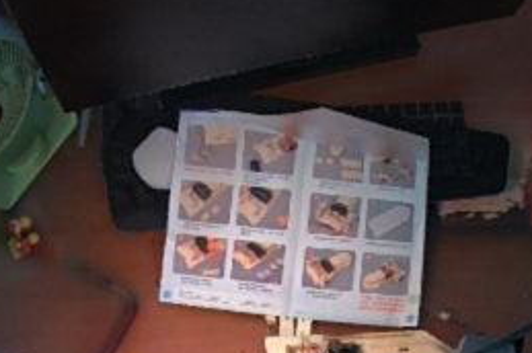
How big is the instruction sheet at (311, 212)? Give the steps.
Physical span ≈ 28.2 cm
Opposite edges: (170, 200), (425, 223)
Span in the image = sqrt((425 - 170)^2 + (223 - 200)^2) = 256 px
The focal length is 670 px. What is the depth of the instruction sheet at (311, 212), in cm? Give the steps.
Distance from the camera = focal length * physical span / span in the image = 670 * 28.2 / 256 = 73.8 cm
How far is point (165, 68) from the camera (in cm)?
64.2
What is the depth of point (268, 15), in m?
0.594
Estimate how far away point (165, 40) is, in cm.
58.9
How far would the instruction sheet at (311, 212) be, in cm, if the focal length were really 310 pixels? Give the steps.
Distance from the camera = focal length * physical span / span in the image = 310 * 28.2 / 256 = 34.1 cm
